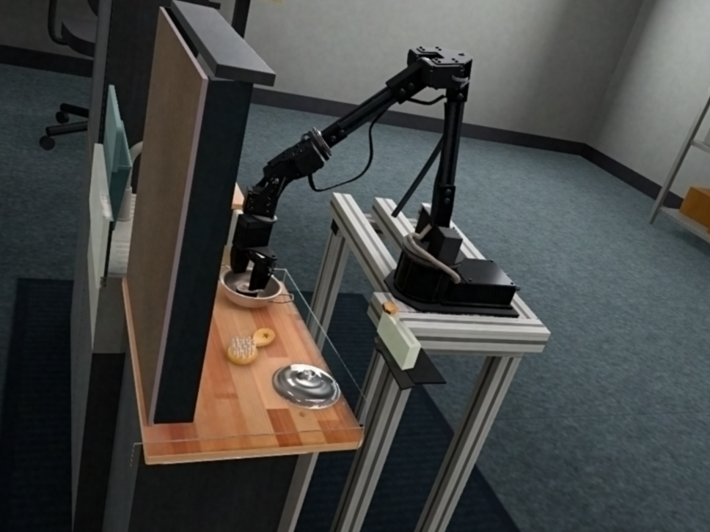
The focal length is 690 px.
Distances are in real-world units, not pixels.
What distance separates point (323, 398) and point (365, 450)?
1.228ft

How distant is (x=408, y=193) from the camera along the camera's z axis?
138.3 centimetres

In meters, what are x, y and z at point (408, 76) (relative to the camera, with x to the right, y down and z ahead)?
(0.073, -0.256, 0.935)

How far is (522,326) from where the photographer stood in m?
1.123

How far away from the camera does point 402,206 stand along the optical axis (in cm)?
138.6

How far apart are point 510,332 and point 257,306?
0.400m

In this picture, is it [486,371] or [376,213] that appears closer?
[486,371]

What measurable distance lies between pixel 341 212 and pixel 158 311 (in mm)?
672

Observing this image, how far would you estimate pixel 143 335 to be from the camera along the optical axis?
83.7 cm

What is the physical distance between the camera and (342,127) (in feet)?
3.138

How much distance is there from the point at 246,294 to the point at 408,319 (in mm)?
248

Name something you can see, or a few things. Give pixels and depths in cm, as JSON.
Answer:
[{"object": "yellow brush", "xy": [249, 349], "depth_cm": 90.7}, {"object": "silver pot lid", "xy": [305, 394], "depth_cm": 87.6}]

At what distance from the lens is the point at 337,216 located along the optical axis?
1393 mm

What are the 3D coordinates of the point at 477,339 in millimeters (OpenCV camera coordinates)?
(192, 115, 1087)

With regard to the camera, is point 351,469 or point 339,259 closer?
point 351,469

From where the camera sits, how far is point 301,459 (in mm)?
1002

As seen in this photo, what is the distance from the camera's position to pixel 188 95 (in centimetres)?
65.7

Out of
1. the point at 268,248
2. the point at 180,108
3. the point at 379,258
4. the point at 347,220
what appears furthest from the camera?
the point at 347,220
